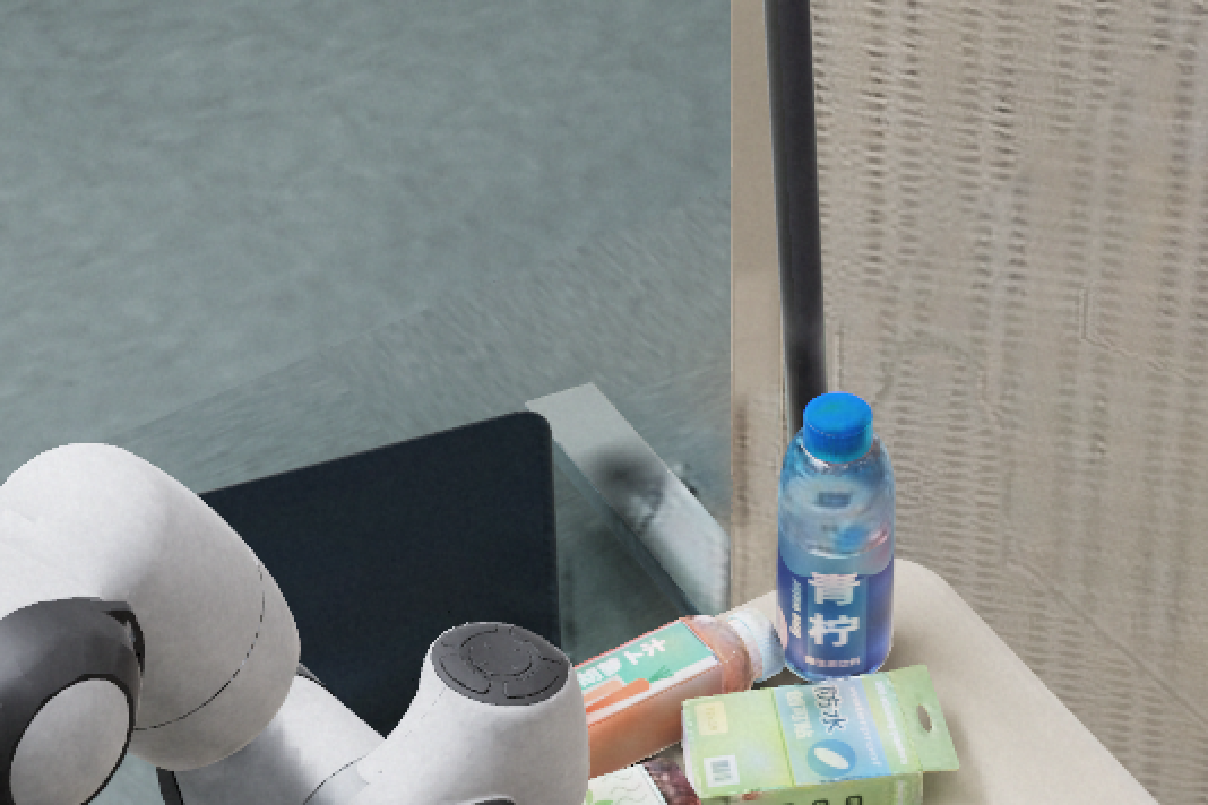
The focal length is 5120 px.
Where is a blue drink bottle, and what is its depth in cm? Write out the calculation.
Pixel: (826, 503)
Endpoints: (778, 554), (893, 557)
Apparent size = √((893 - 778)² + (557 - 554)²) = 115 px
Actual size ≈ 6.8 cm
Distance = focal length · actual size / apparent size = 5120 · 6.8 / 115 = 302.7 cm
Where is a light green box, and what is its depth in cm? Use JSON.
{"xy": [752, 745], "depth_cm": 302.7}
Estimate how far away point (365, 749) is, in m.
2.537
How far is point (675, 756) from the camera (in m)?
3.077
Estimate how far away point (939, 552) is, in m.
3.744
